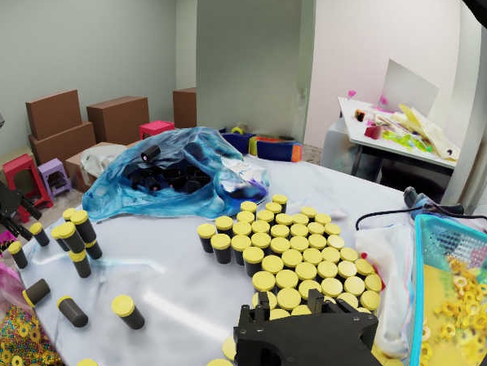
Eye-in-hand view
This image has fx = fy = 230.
Please give the horizontal and the vertical move that line up the jaws with the surface at (428, 218).
right by 33.4cm, up by 4.0cm
left or right of the jaws: the white plastic bag at (387, 256)
right
How far is the surface at (198, 314) displaced sideways from the gripper fingers?
left by 10.1cm
Current distance from fingertips to the surface at (390, 355)?
~17.2cm
